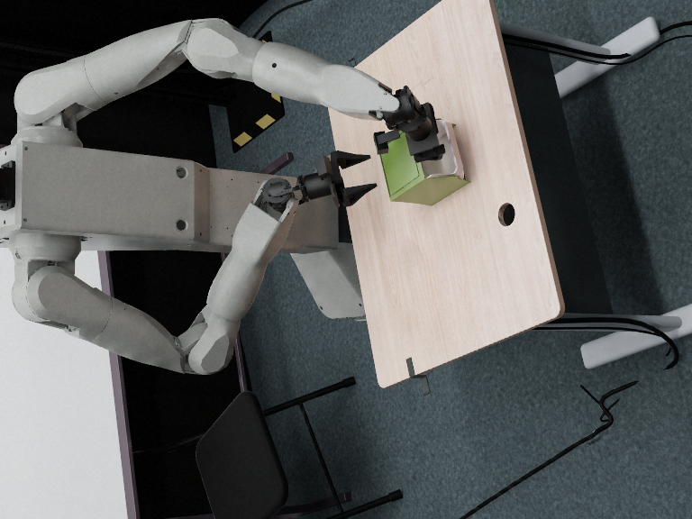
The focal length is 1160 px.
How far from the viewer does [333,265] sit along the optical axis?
126.86 inches

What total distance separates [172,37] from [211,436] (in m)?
1.610

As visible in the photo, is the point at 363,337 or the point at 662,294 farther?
the point at 363,337

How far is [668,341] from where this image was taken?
2747mm

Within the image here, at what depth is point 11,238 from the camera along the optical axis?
251.4cm

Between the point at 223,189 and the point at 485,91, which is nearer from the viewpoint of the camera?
the point at 485,91

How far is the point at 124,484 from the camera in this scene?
3554mm

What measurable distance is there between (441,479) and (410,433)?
0.622 feet

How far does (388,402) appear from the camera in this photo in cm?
369.1

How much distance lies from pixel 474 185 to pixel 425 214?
168mm

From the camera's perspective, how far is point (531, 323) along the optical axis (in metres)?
2.402

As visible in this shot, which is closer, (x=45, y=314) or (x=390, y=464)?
(x=45, y=314)

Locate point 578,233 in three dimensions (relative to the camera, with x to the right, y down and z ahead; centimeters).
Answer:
(54.5, -6.0, 270.7)

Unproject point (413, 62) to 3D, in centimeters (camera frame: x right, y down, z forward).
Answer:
(15.9, -46.6, 273.7)

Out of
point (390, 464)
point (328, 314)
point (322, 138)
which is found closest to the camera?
point (328, 314)

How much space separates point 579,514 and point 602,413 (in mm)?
280

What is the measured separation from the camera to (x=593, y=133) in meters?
3.086

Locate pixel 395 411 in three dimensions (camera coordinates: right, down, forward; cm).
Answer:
(15.6, 48.1, 366.5)

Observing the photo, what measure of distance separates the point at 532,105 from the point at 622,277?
21.27 inches

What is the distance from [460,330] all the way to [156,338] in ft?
2.290

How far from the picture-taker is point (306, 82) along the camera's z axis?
233.9cm

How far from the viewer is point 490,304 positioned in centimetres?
249.7

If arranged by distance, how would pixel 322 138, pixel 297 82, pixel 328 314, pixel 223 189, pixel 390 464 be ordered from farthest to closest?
pixel 322 138, pixel 390 464, pixel 328 314, pixel 223 189, pixel 297 82
